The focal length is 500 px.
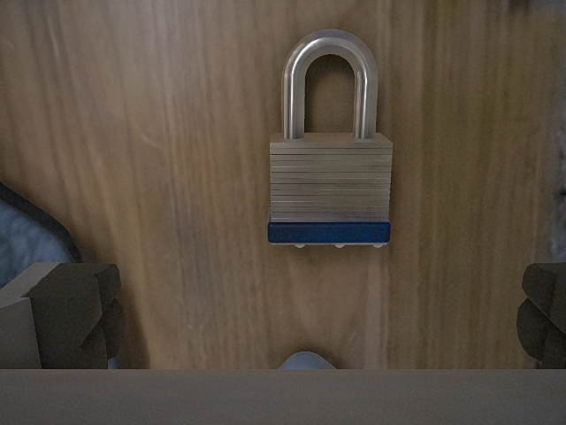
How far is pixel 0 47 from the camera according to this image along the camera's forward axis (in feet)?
0.599

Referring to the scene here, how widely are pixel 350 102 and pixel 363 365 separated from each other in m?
0.114

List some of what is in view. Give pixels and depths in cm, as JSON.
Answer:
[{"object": "padlock", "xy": [335, 189], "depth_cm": 17.3}]

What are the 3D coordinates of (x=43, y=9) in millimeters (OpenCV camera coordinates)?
(-85, -72, 179)

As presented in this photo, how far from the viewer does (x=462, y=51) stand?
183mm

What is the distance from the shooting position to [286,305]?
0.699 feet

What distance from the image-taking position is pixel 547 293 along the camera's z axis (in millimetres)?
89

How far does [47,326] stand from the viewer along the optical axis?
0.263 ft

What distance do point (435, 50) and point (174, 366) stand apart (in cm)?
16.8

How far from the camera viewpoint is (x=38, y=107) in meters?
0.189

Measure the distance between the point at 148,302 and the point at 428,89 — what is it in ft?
0.464

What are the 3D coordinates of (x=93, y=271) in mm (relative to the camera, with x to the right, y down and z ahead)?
(-33, 10, 88)

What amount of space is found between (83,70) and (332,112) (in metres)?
0.093

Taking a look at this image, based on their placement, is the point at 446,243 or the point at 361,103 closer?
the point at 361,103

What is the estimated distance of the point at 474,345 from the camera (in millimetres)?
219

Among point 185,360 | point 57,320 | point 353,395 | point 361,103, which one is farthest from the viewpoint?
point 185,360

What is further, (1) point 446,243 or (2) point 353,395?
(1) point 446,243

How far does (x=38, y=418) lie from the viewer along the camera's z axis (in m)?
0.038
